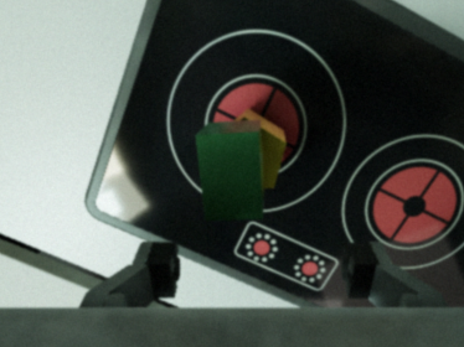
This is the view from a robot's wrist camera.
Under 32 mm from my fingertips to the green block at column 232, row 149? No.
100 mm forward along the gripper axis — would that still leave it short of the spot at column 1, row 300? Yes.
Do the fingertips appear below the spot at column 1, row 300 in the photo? No.
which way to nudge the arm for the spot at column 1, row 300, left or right Left.
